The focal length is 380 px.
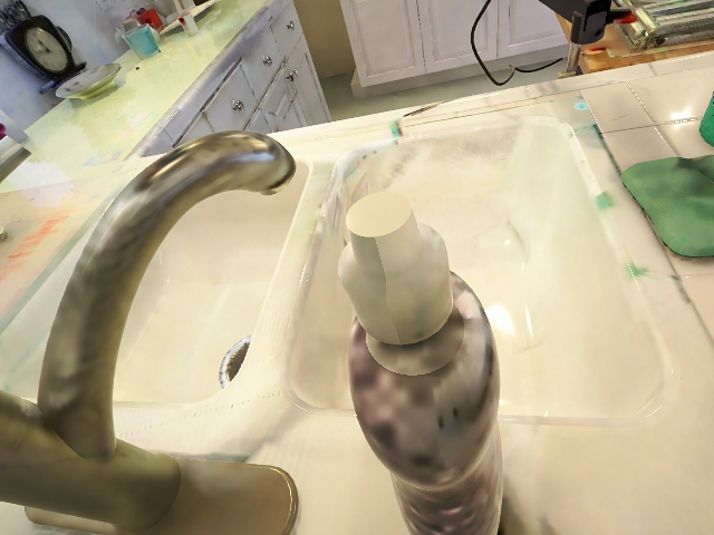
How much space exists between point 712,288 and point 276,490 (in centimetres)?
37.4

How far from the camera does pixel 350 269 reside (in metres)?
0.087

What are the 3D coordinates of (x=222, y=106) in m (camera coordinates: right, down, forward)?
(-0.392, -0.470, 1.099)

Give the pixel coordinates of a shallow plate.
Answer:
(94, 85)

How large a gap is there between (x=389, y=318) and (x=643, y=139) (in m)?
0.496

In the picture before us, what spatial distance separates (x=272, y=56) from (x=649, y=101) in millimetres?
1324

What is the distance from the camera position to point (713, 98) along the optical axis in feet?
1.271

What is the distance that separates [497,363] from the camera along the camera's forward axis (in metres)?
0.100

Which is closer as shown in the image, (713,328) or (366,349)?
(366,349)

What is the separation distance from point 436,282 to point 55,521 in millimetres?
399

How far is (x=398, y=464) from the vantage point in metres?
0.091

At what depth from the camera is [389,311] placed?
0.270 feet

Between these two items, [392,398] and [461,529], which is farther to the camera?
[461,529]

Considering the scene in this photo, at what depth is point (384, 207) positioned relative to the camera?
0.079 meters

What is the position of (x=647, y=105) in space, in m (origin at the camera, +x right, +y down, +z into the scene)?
(0.361, -0.202, 0.467)

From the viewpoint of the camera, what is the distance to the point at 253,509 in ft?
0.891

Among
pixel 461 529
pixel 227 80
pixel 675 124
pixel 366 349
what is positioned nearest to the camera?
pixel 366 349

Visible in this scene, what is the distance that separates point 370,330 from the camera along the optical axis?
0.308ft

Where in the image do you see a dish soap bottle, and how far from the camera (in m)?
(426,341), 0.096 m
